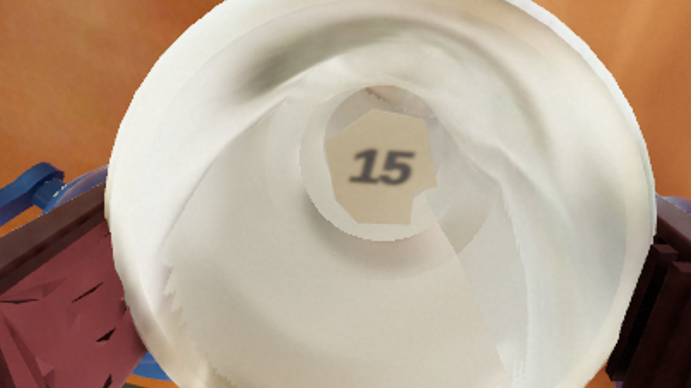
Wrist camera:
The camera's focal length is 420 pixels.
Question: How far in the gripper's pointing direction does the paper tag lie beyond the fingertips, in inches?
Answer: Roughly 1.5 in ahead of the tips.

